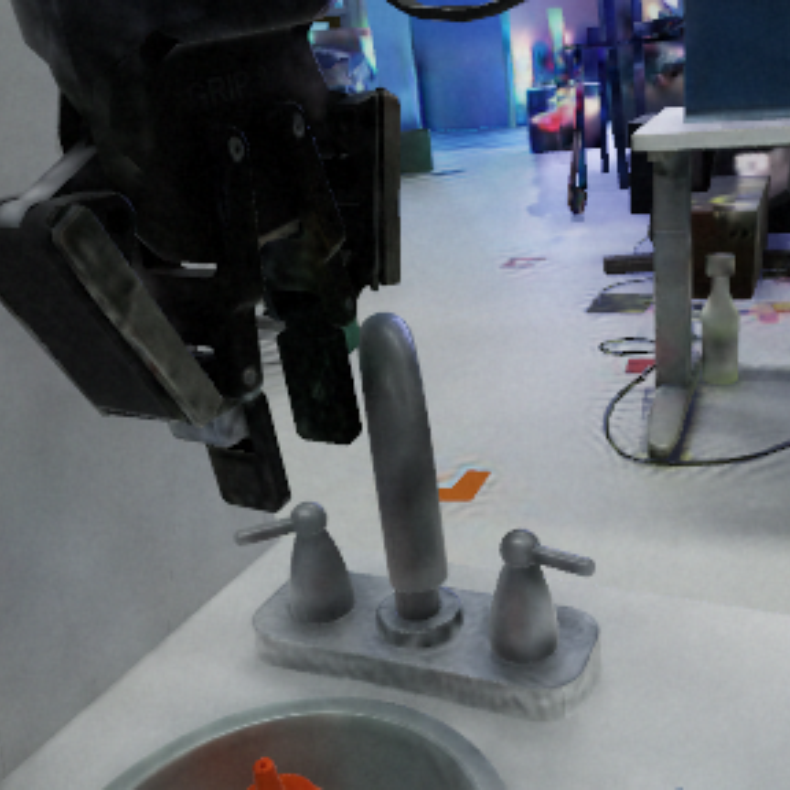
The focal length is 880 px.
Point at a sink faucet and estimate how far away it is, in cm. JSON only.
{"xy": [412, 475], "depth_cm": 26.6}
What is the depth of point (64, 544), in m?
0.358
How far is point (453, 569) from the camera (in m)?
0.455
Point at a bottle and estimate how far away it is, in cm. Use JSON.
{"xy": [720, 336], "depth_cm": 186.2}
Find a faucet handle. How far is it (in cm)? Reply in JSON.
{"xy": [522, 558], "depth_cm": 34.6}
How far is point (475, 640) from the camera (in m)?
0.374
